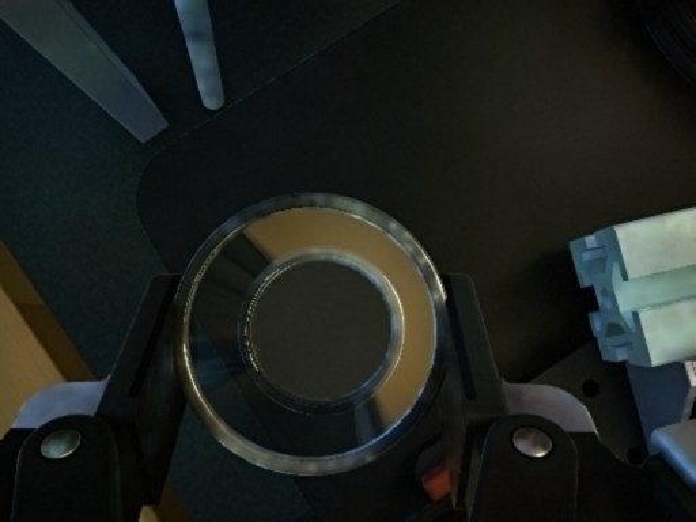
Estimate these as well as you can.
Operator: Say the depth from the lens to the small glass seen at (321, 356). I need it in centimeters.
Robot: Roughly 14.7 cm.
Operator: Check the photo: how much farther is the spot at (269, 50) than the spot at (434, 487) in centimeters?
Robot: Roughly 84.4 cm.
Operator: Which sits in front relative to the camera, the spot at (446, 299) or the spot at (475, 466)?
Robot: The spot at (475, 466).
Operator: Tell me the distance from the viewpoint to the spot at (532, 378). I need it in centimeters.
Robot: Roughly 21.7 cm.
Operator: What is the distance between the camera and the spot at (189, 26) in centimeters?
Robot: Roughly 83.9 cm.
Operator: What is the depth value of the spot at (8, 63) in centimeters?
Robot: Roughly 104.7 cm.
